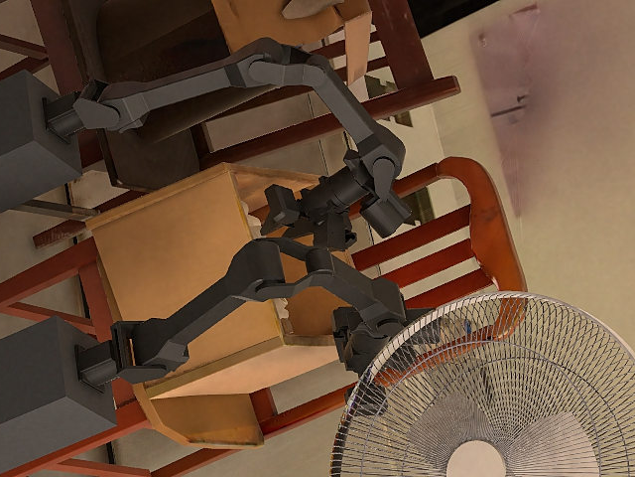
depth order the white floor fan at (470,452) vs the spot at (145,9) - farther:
The spot at (145,9)
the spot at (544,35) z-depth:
4.4 m
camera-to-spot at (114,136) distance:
3.8 m
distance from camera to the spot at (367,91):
4.5 m
